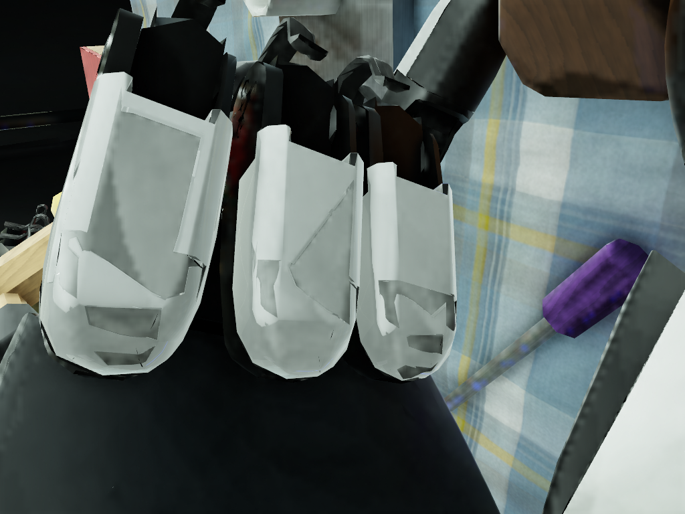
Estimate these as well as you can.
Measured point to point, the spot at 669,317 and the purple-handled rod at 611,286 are 11.4 cm apart.
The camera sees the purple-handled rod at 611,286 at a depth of 16.1 cm.
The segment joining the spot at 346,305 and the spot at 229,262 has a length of 1.7 cm.
